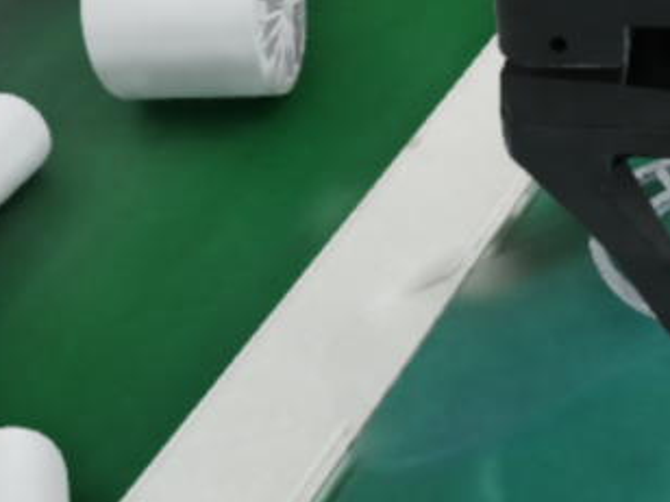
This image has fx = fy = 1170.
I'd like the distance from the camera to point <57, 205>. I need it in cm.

35cm.

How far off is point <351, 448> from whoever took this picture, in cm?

27cm.

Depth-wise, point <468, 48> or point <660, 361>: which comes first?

Point <660, 361>.

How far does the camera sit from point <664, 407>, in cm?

26cm.

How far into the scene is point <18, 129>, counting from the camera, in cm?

35cm.

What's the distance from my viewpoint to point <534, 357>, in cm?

28cm.

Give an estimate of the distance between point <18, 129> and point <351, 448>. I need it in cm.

15cm.

